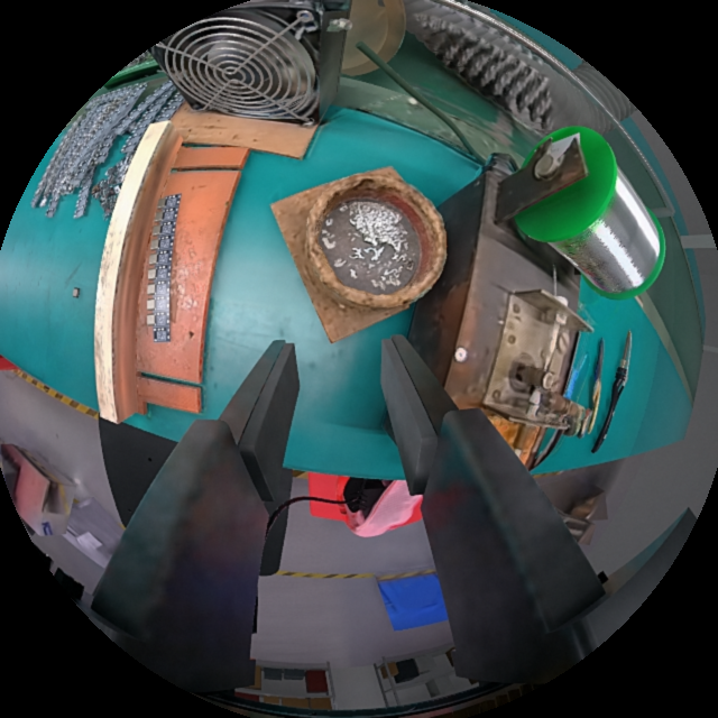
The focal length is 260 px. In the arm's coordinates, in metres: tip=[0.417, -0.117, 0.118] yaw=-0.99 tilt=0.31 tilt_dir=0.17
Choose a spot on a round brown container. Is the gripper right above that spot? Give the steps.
Round brown container: at (349, 310)
Going straight down, the gripper lands at: (324, 339)
Gap right in the image ≈ 0.018 m
Gap up in the image ≈ 0.020 m
Image right, in the arm's axes = (cos(yaw), sin(yaw)) = (cos(-0.99), sin(-0.99)) = (0.549, -0.836)
Image up, in the arm's axes = (-sin(yaw), cos(yaw)) = (0.836, 0.549)
Move = gap right × image right + gap up × image up = 0.018 × (0.549, -0.836) + 0.020 × (0.836, 0.549) = (0.027, -0.004) m
Target = tip + move = (0.417, -0.117) + (0.027, -0.004) = (0.444, -0.121) m
Length of the move = √(0.027² + (-0.004)²) = 0.027 m
Lined up (within 0.02 m)? 0.027 ≥ 0.02, so no
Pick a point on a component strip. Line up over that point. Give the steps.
Component strip: at (160, 332)
Going straight down, the gripper lands at: (324, 339)
Gap right in the image ≈ -0.117 m
Gap up in the image ≈ 0.015 m
Image right, in the arm's axes = (cos(yaw), sin(yaw)) = (cos(-0.99), sin(-0.99)) = (0.549, -0.836)
Image up, in the arm's axes = (-sin(yaw), cos(yaw)) = (0.836, 0.549)
Move = gap right × image right + gap up × image up = -0.117 × (0.549, -0.836) + 0.015 × (0.836, 0.549) = (-0.052, 0.106) m
Target = tip + move = (0.417, -0.117) + (-0.052, 0.106) = (0.365, -0.011) m
Length of the move = √((-0.052)² + 0.106²) = 0.118 m
Lined up already (within 0.02 m)? 0.118 ≥ 0.02, so no
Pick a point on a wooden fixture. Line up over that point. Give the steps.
Wooden fixture: at (129, 273)
Going straight down, the gripper lands at: (324, 339)
Gap right in the image ≈ -0.136 m
Gap up in the image ≈ 0.058 m
Image right, in the arm's axes = (cos(yaw), sin(yaw)) = (cos(-0.99), sin(-0.99)) = (0.549, -0.836)
Image up, in the arm's axes = (-sin(yaw), cos(yaw)) = (0.836, 0.549)
Move = gap right × image right + gap up × image up = -0.136 × (0.549, -0.836) + 0.058 × (0.836, 0.549) = (-0.026, 0.146) m
Target = tip + move = (0.417, -0.117) + (-0.026, 0.146) = (0.391, 0.029) m
Length of the move = √((-0.026)² + 0.146²) = 0.148 m
Lined up already (within 0.02 m)? 0.148 ≥ 0.02, so no
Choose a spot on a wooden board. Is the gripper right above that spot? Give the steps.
Wooden board: at (295, 134)
Going straight down, the gripper lands at: (324, 339)
Gap right in the image ≈ -0.021 m
Gap up in the image ≈ 0.162 m
Image right, in the arm's axes = (cos(yaw), sin(yaw)) = (cos(-0.99), sin(-0.99)) = (0.549, -0.836)
Image up, in the arm's axes = (-sin(yaw), cos(yaw)) = (0.836, 0.549)
Move = gap right × image right + gap up × image up = -0.021 × (0.549, -0.836) + 0.162 × (0.836, 0.549) = (0.124, 0.106) m
Target = tip + move = (0.417, -0.117) + (0.124, 0.106) = (0.541, -0.011) m
Length of the move = √(0.124² + 0.106²) = 0.163 m
Lined up (within 0.02 m)? 0.163 ≥ 0.02, so no
